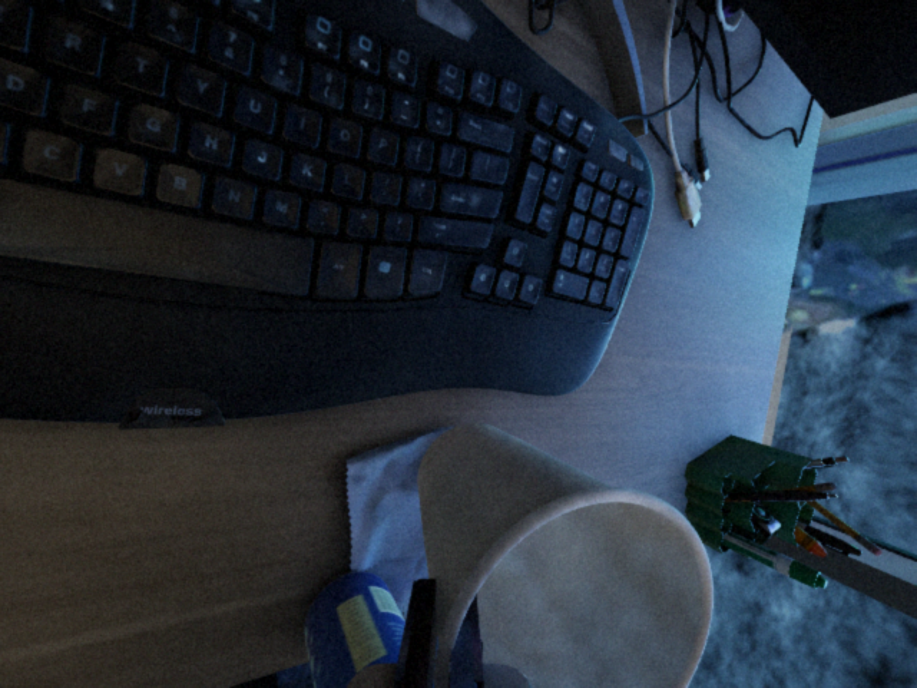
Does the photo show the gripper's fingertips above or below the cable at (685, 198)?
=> Below
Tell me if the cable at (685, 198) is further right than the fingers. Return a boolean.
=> True
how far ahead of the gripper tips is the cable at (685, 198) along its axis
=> 288 millimetres
